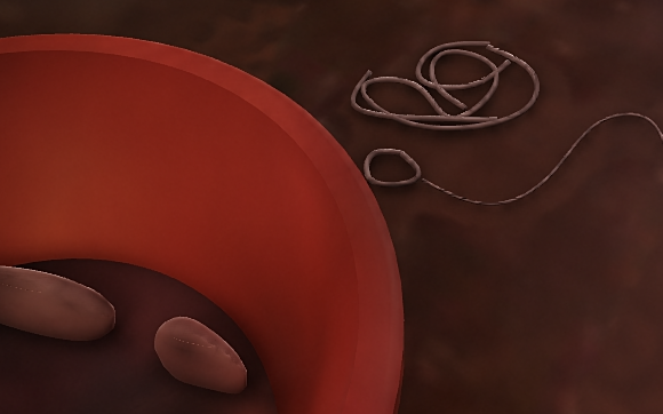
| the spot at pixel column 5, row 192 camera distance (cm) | 45.9 |
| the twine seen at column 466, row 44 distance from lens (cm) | 54.9 |
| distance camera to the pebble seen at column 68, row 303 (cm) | 43.0 |
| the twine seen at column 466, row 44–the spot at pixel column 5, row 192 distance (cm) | 22.7 |
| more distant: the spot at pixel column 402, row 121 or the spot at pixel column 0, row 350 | spot at pixel column 402, row 121 |
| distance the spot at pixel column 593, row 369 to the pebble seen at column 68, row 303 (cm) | 19.6 |
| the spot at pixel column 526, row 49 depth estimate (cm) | 54.8 |
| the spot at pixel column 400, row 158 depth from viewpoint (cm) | 50.7 |
